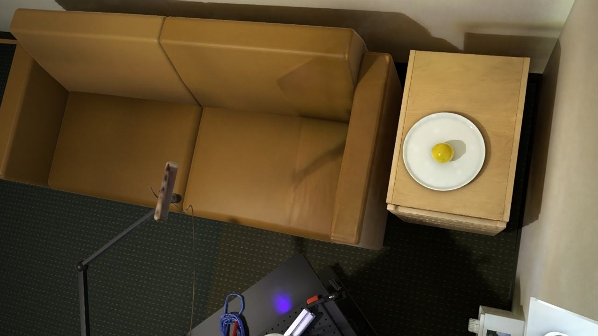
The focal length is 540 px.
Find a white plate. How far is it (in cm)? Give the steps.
Position in the image: (467, 154)
Endpoints: (402, 151), (485, 151)
Span in the image = 485 - 402 = 83 px
Actual span ~ 26.7 cm
Distance from the camera = focal length * actual span / span in the image = 540 * 26.7 / 83 = 173.7 cm
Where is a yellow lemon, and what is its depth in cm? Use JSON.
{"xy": [441, 154], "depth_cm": 174.0}
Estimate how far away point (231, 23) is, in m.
1.989
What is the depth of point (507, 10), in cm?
186.0
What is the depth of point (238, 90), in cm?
220.4
